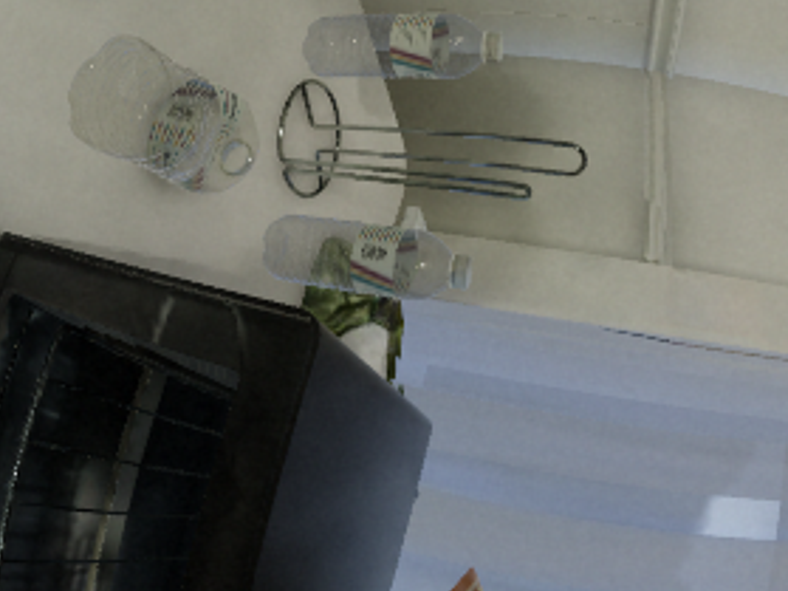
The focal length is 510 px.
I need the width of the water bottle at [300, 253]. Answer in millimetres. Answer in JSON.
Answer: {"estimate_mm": 59}
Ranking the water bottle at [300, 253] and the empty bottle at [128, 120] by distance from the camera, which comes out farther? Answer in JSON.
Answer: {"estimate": "water bottle"}
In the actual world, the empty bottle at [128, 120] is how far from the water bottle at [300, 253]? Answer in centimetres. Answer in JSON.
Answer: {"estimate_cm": 24.4}
